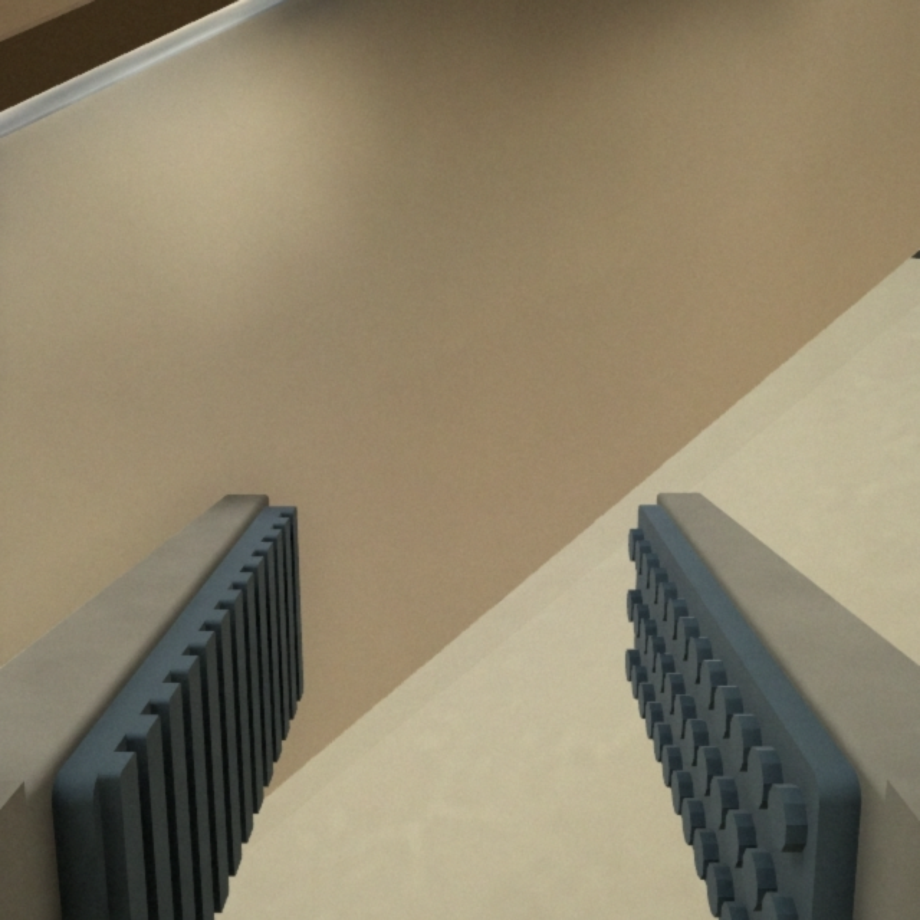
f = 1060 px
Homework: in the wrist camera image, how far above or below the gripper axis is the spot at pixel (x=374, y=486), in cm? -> The vertical component of the spot at pixel (x=374, y=486)'s offset from the gripper axis, in the wrist image, is 0.8 centimetres up.
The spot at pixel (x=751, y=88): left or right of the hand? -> To bring the tool in line with the spot at pixel (x=751, y=88), nudge it right.
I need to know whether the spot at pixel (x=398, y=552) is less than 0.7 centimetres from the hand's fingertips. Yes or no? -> No
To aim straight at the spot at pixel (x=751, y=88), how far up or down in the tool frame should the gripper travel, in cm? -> Relative to where the jaws point in the wrist view, the spot at pixel (x=751, y=88) is 5.3 centimetres up.
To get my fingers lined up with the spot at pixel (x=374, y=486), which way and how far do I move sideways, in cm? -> The lateral offset of the spot at pixel (x=374, y=486) from the gripper fingertips is 1.0 centimetres left.
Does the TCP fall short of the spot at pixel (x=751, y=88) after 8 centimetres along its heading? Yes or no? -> No
